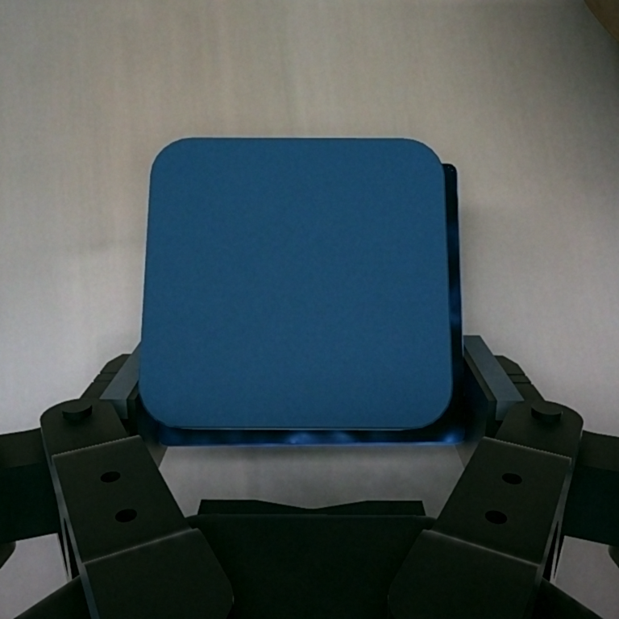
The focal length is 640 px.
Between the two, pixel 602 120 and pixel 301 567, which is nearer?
pixel 301 567

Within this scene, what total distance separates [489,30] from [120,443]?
15.8cm

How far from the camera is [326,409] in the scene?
11.9cm

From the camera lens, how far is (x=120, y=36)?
0.605ft

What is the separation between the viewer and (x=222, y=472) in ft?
0.526

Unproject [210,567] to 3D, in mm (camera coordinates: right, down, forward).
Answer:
(-10, 26, 63)

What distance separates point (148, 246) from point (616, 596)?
0.137 m

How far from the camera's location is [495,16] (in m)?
0.185

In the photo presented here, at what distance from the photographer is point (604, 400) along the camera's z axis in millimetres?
164

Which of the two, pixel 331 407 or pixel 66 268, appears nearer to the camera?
pixel 331 407

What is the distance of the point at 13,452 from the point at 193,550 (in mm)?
56

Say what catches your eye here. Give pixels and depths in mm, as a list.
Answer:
- blue square block (260,298): 123 mm

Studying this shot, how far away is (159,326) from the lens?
4.79 inches

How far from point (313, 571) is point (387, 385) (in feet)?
0.162

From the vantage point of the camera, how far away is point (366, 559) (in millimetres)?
77

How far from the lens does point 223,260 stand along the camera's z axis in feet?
0.408

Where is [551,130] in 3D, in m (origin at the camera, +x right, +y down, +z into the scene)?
(0.068, -0.050, 0.178)

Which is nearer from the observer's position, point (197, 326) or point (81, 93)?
point (197, 326)
